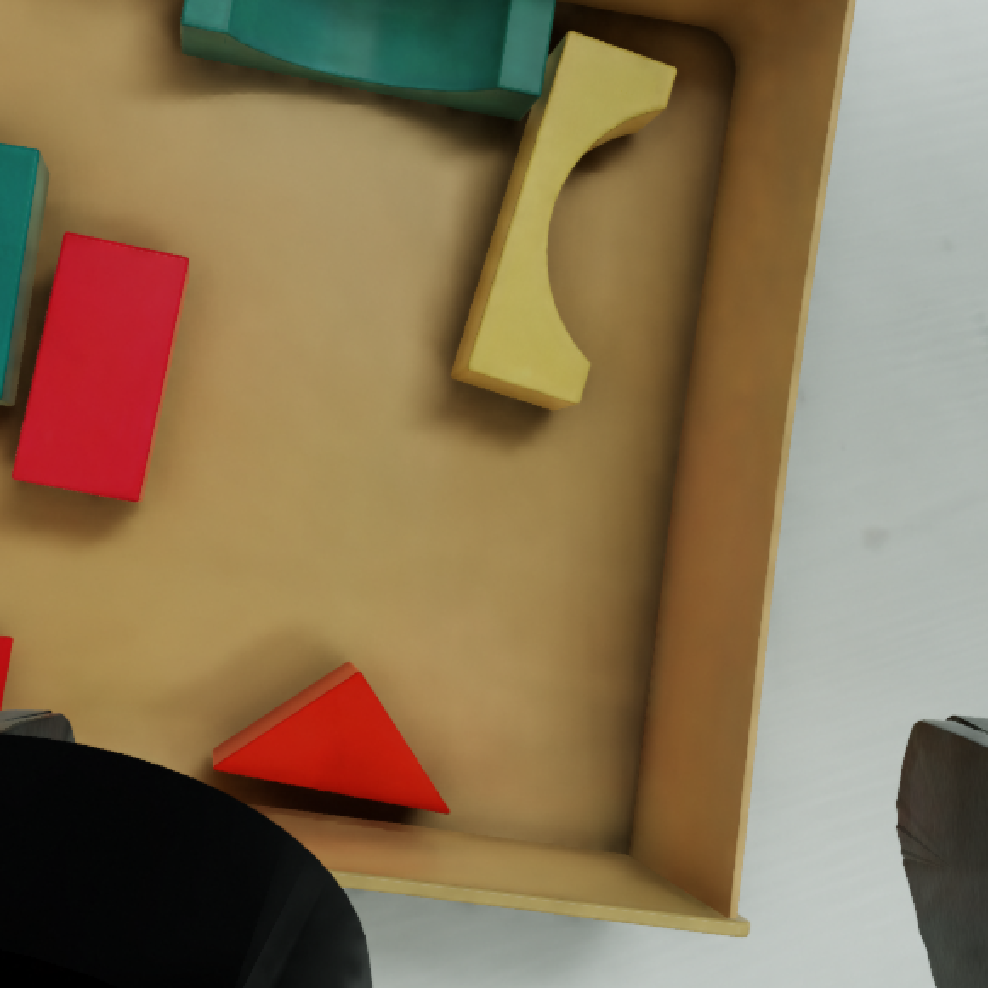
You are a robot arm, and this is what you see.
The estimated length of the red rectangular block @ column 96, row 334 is 50 mm.
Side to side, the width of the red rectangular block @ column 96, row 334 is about 26 mm.
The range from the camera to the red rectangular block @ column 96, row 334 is 346 mm.
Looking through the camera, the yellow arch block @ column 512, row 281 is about 363 mm away.
